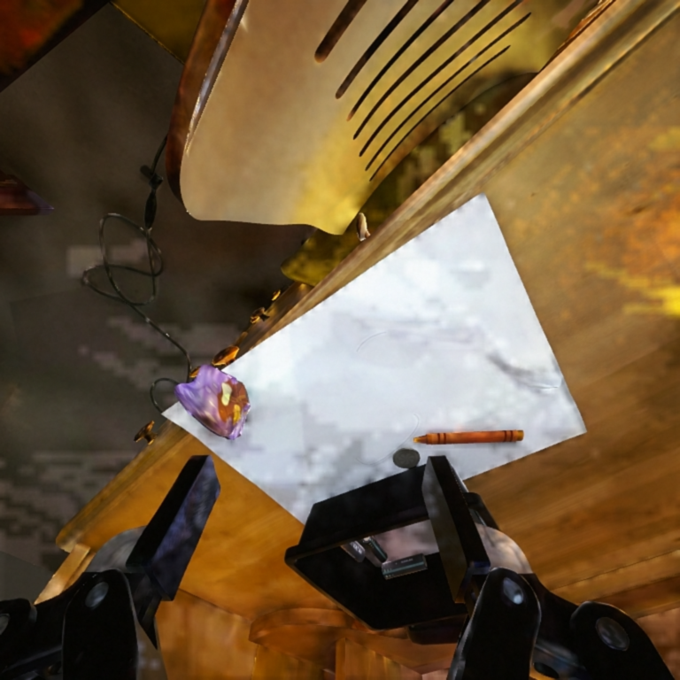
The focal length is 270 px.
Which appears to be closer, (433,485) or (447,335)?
(433,485)

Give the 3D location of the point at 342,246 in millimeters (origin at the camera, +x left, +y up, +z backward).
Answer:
(-4, 157, -456)

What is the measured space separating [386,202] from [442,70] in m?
0.178

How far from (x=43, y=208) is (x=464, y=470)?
4.326 ft

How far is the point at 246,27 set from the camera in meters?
0.105

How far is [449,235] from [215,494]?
179mm

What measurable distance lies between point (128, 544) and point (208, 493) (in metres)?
0.028

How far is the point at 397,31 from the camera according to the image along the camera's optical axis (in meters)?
0.169

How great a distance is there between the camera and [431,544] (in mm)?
297

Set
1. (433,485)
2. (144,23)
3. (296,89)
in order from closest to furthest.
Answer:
1. (433,485)
2. (296,89)
3. (144,23)

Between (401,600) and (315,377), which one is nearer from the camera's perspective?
(315,377)

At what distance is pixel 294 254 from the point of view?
48.9 centimetres

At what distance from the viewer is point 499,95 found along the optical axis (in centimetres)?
36.4

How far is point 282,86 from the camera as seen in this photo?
0.139 m

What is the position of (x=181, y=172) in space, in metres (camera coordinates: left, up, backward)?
(0.075, 0.079, -0.127)

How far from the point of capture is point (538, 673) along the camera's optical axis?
0.065 m

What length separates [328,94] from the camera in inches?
6.55
